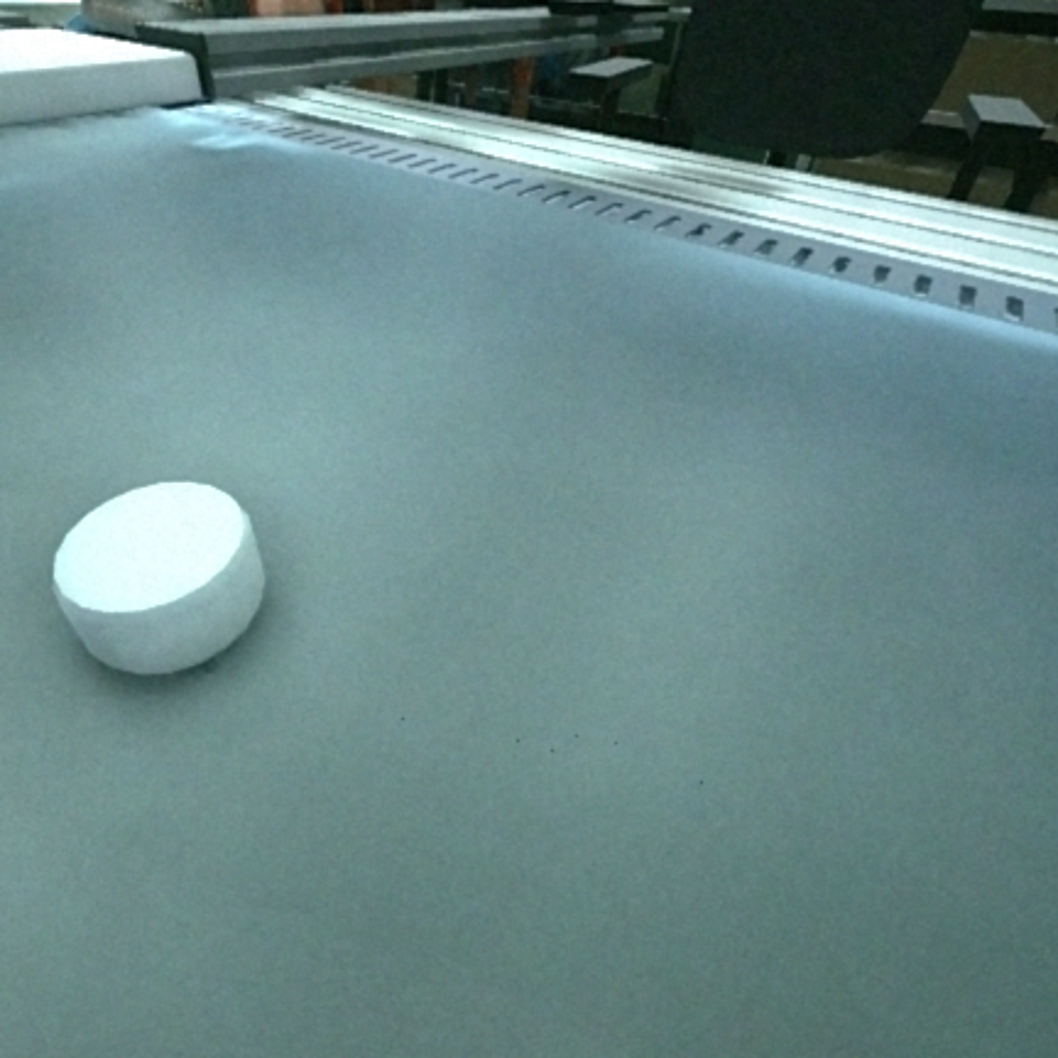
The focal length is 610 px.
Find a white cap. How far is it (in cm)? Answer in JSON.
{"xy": [140, 603], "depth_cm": 6.4}
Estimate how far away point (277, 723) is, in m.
0.069
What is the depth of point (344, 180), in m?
0.232
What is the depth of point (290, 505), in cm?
9.6
